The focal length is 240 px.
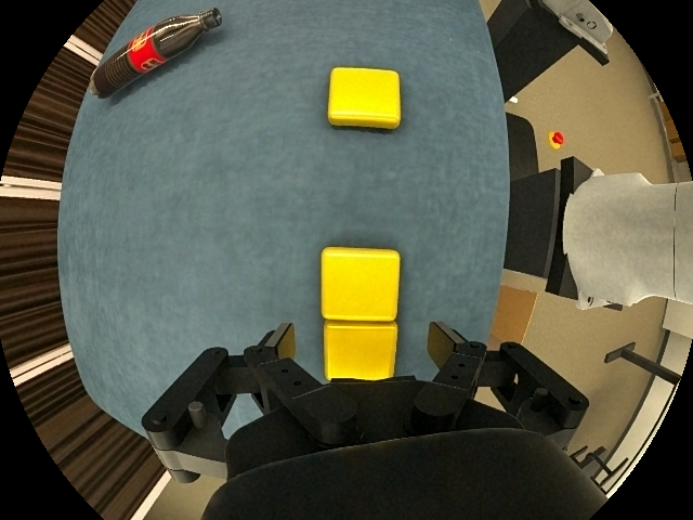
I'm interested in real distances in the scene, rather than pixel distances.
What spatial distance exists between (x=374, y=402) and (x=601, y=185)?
320mm

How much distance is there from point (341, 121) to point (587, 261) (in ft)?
0.963

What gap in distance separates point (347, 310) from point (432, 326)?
87 mm

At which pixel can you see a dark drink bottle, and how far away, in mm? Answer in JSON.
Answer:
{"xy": [182, 40], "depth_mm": 167}

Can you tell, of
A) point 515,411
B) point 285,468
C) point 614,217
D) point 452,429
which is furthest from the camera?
point 614,217

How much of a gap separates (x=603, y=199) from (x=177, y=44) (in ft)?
1.721

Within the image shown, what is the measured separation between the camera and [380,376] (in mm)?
213

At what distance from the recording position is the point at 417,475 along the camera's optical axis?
17 millimetres

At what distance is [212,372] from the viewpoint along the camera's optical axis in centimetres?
7.5

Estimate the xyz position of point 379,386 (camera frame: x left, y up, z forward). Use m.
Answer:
(-0.011, -0.043, 0.075)

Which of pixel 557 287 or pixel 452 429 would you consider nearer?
pixel 452 429

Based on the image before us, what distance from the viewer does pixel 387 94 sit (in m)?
0.188

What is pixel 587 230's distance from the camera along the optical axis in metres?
0.166

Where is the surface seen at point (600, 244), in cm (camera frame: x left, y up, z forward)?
(-25.6, 1.6, 15.1)

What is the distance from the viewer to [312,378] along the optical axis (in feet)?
0.230

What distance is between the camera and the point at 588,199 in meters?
0.168

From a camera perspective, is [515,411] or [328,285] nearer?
[515,411]

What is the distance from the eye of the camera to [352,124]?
20.2 cm

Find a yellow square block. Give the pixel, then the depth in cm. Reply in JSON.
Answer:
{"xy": [367, 293], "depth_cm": 20.6}
